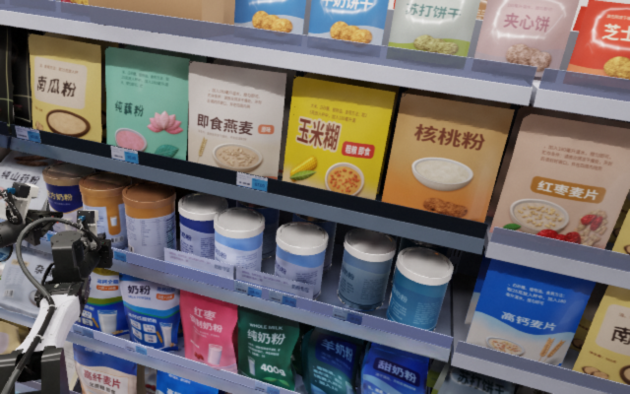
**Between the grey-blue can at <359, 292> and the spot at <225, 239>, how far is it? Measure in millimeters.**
358 mm.

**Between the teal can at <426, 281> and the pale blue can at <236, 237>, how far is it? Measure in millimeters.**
462 mm.

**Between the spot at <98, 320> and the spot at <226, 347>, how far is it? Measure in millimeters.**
431 mm.

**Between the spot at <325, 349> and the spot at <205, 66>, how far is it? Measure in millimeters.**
782 mm.

